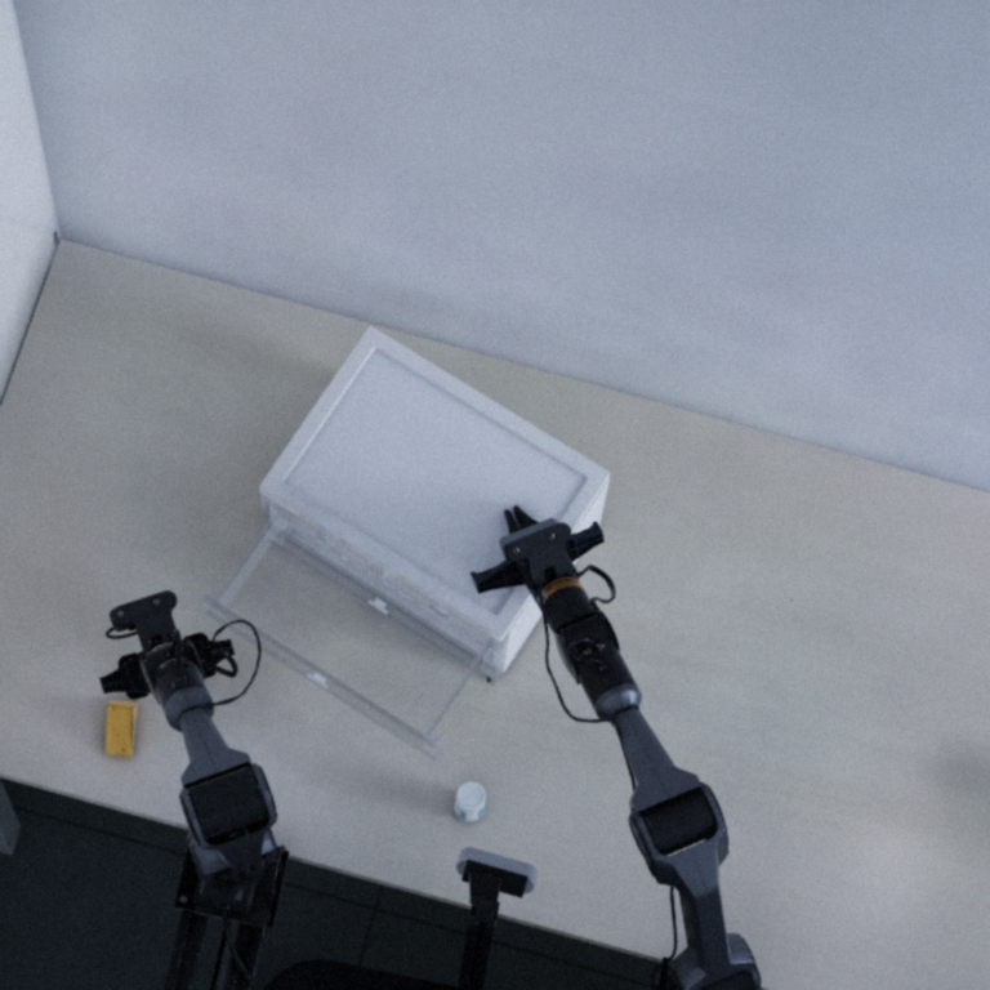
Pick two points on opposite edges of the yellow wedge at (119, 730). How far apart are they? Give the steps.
Physical span ≈ 6.8 cm
Endpoints: (117, 755), (122, 701)
Apparent span = √((122 − 117)² + (755 − 701)²) = 54 px
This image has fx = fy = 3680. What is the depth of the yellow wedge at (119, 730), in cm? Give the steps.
Distance = focal length × physical span ÷ apparent span = 3680 × 6.8 ÷ 54 = 463.4 cm
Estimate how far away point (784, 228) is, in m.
4.069
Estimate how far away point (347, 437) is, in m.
4.453
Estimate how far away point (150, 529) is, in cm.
465.2
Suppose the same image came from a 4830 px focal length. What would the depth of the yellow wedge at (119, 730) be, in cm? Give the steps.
Distance = focal length × physical span ÷ apparent span = 4830 × 6.8 ÷ 54 = 608.2 cm
